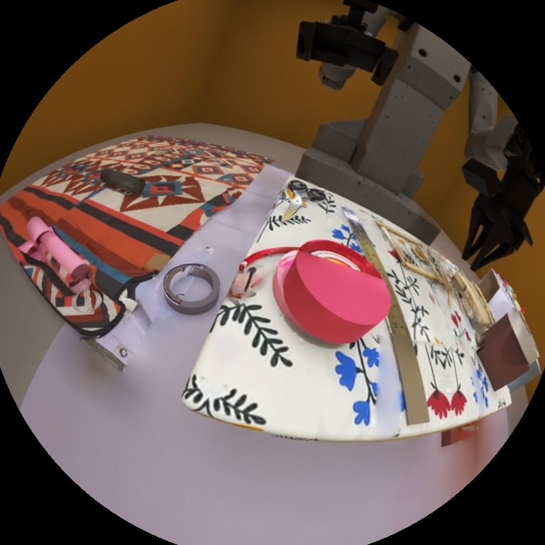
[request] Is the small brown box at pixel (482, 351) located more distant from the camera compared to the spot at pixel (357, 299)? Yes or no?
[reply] Yes.
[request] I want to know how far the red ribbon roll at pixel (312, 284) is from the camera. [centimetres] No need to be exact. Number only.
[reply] 11
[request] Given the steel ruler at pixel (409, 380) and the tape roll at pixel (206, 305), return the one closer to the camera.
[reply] steel ruler
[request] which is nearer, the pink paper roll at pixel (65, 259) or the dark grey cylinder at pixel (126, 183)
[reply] pink paper roll
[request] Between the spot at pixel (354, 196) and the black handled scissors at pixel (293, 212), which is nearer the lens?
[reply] black handled scissors at pixel (293, 212)
